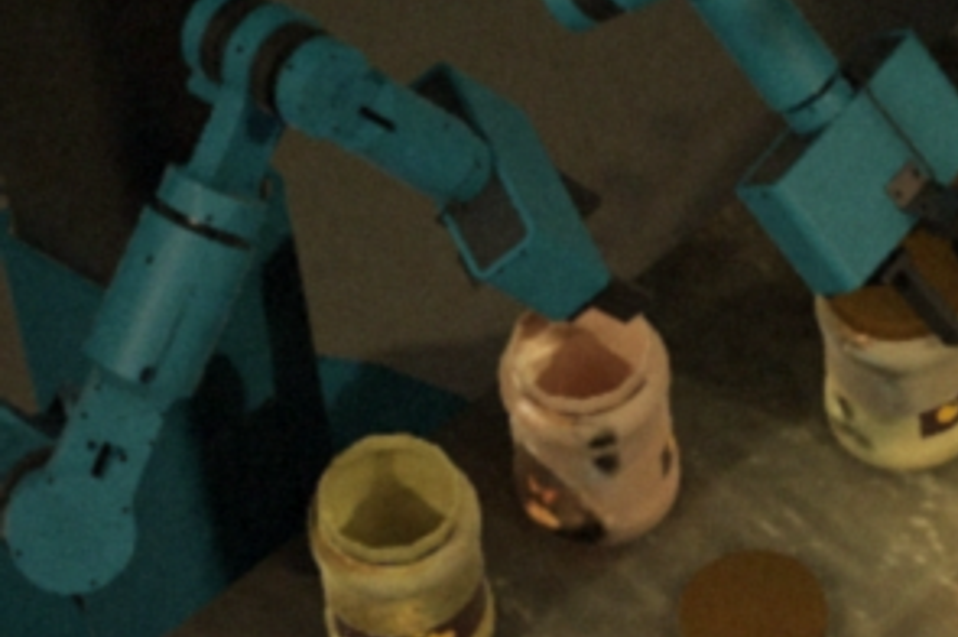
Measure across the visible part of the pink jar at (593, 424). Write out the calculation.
Real size ≈ 9.4 cm
Opposite edges: (513, 433), (668, 417)
Apparent size = √((668 - 513)² + (433 - 417)²) = 156 px
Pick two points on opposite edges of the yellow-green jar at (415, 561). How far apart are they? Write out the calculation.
Real size ≈ 9.6 cm
Opposite edges: (321, 576), (480, 552)
Apparent size = √((480 - 321)² + (576 - 552)²) = 161 px
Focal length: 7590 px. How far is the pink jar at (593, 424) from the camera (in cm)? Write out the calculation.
Distance = focal length × real size / apparent size = 7590 × 9.4 / 156 = 457.3 cm
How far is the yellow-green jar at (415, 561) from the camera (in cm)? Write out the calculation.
Distance = focal length × real size / apparent size = 7590 × 9.6 / 161 = 452.6 cm
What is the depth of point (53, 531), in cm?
433.1
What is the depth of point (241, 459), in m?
5.008
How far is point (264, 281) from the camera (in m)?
4.911
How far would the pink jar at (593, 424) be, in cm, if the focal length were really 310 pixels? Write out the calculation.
Distance = focal length × real size / apparent size = 310 × 9.4 / 156 = 18.7 cm
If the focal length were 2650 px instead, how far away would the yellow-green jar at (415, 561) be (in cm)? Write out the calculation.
Distance = focal length × real size / apparent size = 2650 × 9.6 / 161 = 158.0 cm
